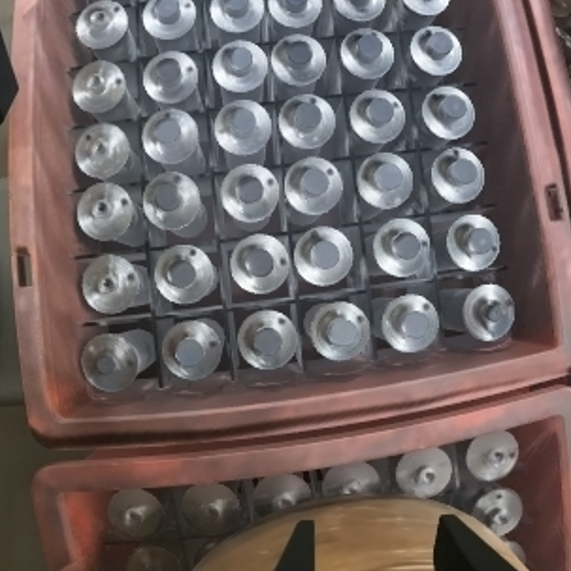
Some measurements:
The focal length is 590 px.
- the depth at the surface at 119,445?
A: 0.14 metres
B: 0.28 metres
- B: 0.28 metres
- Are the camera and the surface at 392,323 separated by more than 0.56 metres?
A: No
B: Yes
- A: No
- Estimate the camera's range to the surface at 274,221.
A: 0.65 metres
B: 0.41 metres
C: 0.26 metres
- B: 0.41 metres
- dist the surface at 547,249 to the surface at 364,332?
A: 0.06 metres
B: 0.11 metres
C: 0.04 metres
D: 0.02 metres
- B: 0.11 metres
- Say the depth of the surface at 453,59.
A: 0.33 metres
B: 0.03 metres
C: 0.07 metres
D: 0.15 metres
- A: 0.33 metres
